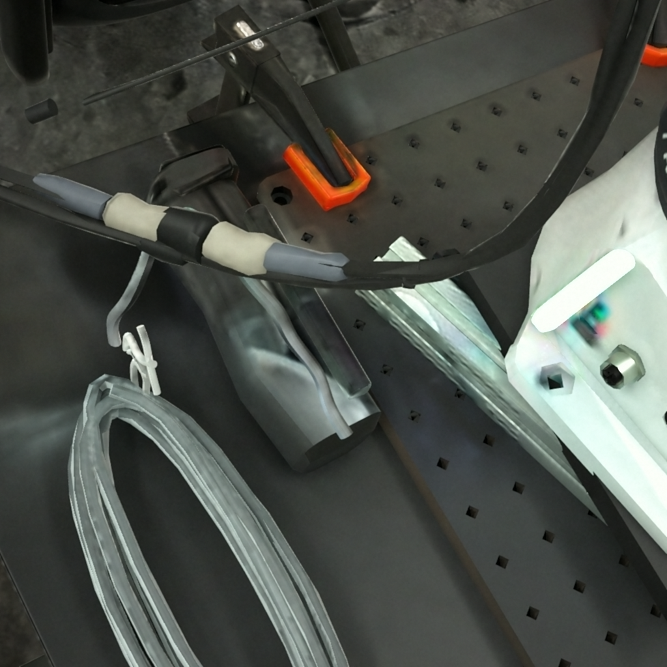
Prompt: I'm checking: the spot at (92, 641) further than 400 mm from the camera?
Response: Yes.

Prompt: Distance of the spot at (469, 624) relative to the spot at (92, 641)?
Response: 162 mm.

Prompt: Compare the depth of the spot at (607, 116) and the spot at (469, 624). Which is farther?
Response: The spot at (469, 624).

